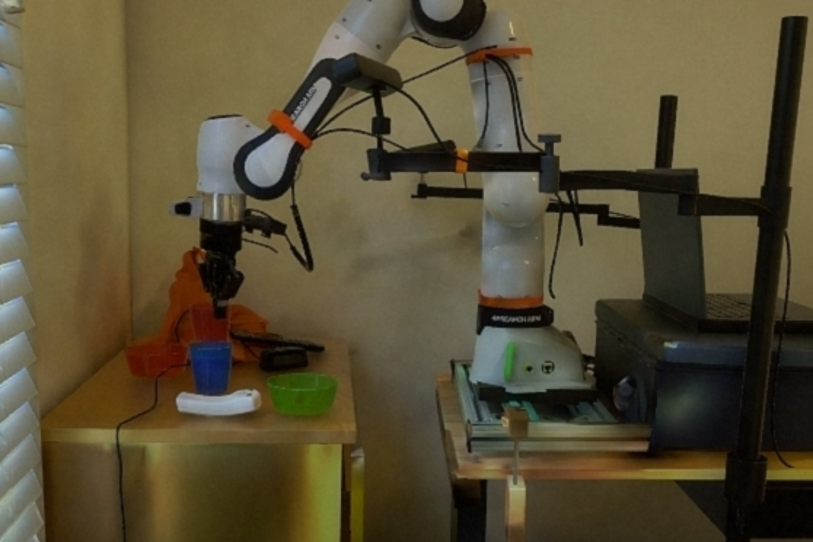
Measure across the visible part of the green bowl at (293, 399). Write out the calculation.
Actual size ≈ 10.7 cm
Opposite edges: (269, 394), (336, 394)
Size in the image = 336 − 269 = 67 px
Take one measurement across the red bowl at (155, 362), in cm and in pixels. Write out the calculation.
Actual size ≈ 11.0 cm
Opposite edges: (126, 363), (187, 357)
Size in the image = √((187 − 126)² + (363 − 357)²) = 61 px
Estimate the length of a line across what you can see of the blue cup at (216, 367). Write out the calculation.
Actual size ≈ 6.4 cm
Opposite edges: (192, 367), (230, 367)
Size in the image = 230 − 192 = 38 px
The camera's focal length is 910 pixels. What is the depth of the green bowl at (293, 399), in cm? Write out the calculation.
Depth = focal length × actual size ÷ size in the image = 910 × 10.7 ÷ 67 = 145.3 cm
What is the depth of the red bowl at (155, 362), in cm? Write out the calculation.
Depth = focal length × actual size ÷ size in the image = 910 × 11.0 ÷ 61 = 164.1 cm
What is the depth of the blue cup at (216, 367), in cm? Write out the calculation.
Depth = focal length × actual size ÷ size in the image = 910 × 6.4 ÷ 38 = 153.3 cm
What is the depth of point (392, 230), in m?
2.202
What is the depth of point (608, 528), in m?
2.400
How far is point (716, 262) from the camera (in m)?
2.286
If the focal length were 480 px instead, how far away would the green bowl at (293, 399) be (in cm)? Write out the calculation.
Depth = focal length × actual size ÷ size in the image = 480 × 10.7 ÷ 67 = 76.7 cm
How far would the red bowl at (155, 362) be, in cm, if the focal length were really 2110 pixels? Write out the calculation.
Depth = focal length × actual size ÷ size in the image = 2110 × 11.0 ÷ 61 = 380.5 cm
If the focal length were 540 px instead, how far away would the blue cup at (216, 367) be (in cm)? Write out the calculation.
Depth = focal length × actual size ÷ size in the image = 540 × 6.4 ÷ 38 = 90.9 cm
